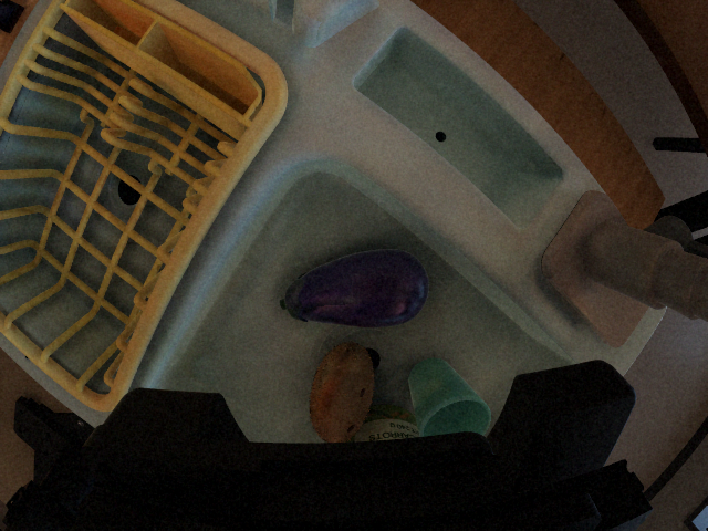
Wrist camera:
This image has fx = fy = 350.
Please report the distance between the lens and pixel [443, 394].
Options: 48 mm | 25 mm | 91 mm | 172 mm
172 mm
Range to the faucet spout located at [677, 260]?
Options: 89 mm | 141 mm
89 mm
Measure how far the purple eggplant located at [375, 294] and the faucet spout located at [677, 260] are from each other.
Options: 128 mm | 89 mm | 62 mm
128 mm
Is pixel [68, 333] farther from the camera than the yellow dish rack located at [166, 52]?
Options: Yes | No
Yes
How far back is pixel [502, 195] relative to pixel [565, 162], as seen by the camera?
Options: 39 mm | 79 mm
39 mm
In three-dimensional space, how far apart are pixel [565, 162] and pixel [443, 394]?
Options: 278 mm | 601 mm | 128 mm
128 mm
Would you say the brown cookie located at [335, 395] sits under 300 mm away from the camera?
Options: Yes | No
Yes
